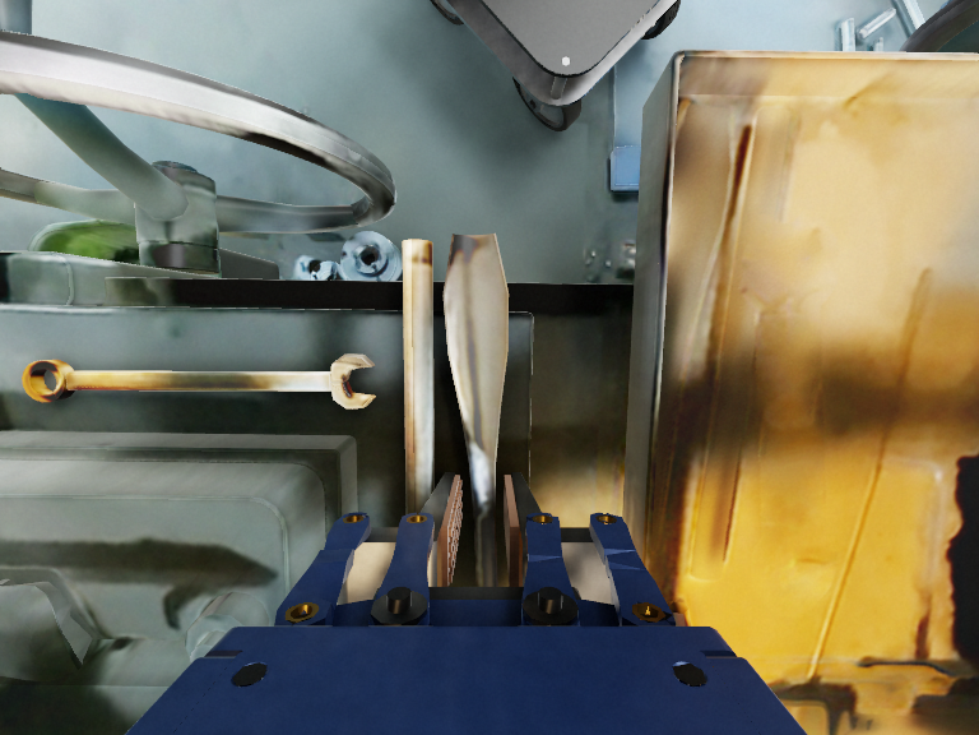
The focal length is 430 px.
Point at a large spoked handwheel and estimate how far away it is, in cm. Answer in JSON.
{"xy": [74, 75], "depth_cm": 17.4}
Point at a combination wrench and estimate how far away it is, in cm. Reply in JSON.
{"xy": [218, 382], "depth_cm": 19.1}
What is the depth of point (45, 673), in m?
0.131
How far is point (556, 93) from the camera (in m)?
0.739
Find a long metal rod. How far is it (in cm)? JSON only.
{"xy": [420, 294], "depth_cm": 18.0}
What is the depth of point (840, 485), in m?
0.191
